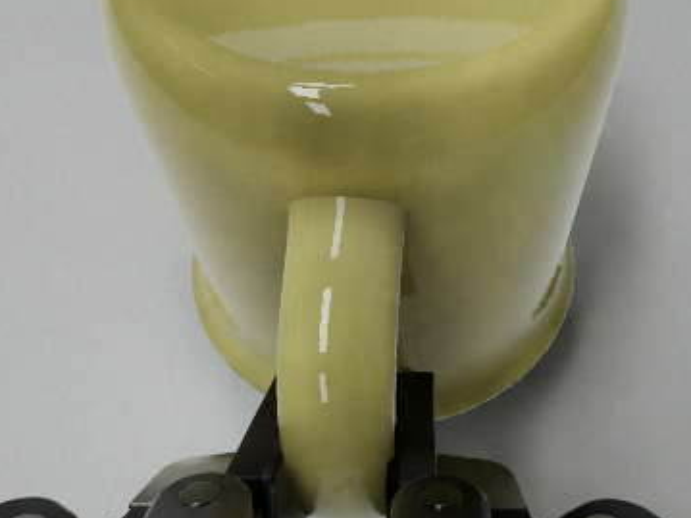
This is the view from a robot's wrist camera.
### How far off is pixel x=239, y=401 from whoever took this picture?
19.6 centimetres

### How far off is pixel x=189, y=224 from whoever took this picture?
13.4 centimetres

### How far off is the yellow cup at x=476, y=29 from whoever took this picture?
10.2 centimetres

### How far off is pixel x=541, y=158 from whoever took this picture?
10.5 centimetres

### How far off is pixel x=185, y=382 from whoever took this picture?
20.0 centimetres

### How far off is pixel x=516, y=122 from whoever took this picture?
9.7 centimetres

